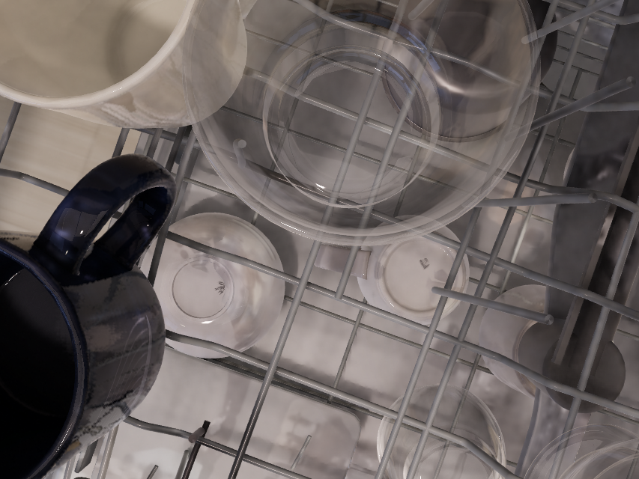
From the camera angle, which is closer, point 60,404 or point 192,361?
point 60,404

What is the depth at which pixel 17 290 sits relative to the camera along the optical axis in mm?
357

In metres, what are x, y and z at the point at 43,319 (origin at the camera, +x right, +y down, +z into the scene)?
(-0.112, 0.033, 0.356)

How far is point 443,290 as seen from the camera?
0.35 meters

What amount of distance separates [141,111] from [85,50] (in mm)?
78

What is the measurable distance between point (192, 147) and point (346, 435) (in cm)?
35.2

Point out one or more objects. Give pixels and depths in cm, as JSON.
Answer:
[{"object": "dishwasher rack", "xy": [604, 235], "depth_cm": 34.3}]

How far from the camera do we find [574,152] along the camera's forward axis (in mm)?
414

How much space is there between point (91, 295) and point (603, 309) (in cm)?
19.3

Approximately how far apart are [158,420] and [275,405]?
0.09 m

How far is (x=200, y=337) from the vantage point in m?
0.62

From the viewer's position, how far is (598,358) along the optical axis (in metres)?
0.35

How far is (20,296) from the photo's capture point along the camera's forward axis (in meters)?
0.36

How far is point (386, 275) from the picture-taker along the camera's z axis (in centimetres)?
55.4

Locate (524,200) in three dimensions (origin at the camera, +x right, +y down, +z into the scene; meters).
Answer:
(0.072, -0.014, 0.305)

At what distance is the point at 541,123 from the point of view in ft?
1.07

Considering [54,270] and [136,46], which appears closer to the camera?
[54,270]
